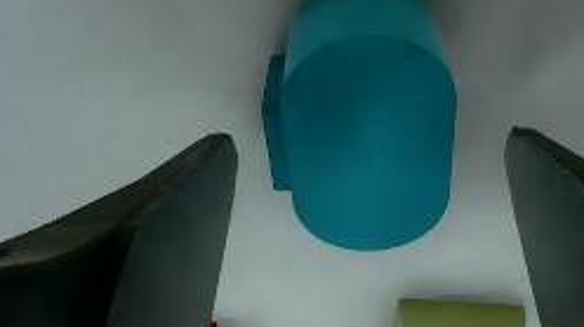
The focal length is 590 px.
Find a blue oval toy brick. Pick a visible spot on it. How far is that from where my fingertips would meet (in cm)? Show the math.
Where the fingertips would meet: pixel (369, 124), depth ≈ 14.6 cm
Blue oval toy brick: pixel (363, 41), depth ≈ 11.9 cm
Ahead = object depth - fingertip depth = 11.9 - 14.6 = -2.7 cm
Right of the fingertips ≈ -0.1 cm
Down from the fingertips ≈ -1.7 cm
Distance = √(ahead² + right² + down²) = √((-2.7)² + (-0.1)² + (-1.7)²) = 3.2 cm
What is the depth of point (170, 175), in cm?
11.5
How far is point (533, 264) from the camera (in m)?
0.134
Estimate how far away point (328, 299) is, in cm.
21.6
